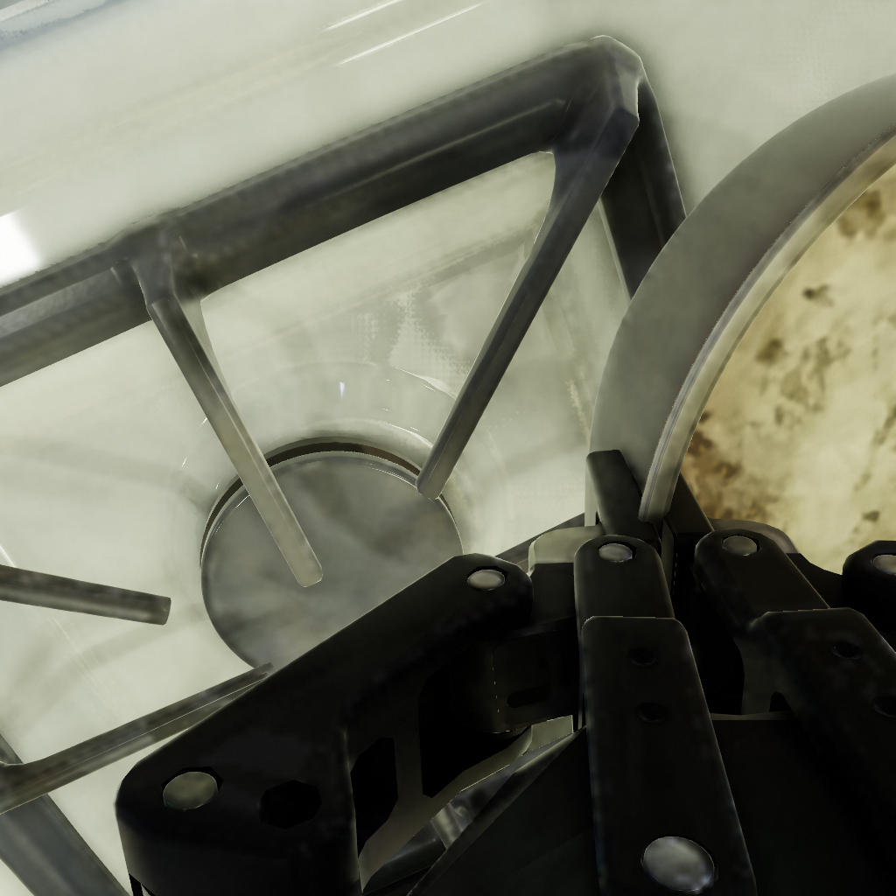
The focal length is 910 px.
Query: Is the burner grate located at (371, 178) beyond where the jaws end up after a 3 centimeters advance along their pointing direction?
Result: yep
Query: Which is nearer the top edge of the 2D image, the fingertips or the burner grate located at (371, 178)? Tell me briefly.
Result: The burner grate located at (371, 178) is closer to the top edge than the fingertips.
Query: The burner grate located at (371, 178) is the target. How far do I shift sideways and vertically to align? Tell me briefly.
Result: Correction is 5.3 centimeters left and 4.8 centimeters up.
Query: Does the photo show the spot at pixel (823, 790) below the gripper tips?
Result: Yep.
